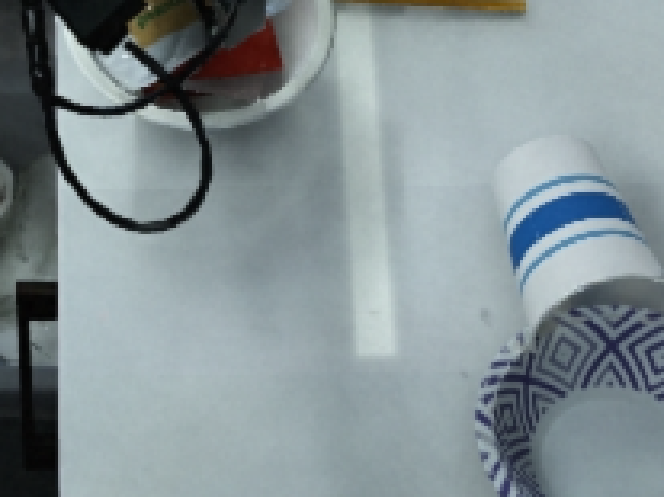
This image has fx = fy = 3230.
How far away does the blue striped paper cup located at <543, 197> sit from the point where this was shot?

1.80 m

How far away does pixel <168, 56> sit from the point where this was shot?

1.82 m

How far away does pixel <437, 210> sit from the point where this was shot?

1.87 m

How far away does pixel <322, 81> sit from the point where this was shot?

1.91 m

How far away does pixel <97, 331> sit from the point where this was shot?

1.81 m

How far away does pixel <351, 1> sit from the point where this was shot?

1.94 m

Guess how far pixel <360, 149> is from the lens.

1.89 m

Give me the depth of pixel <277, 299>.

1.83 m

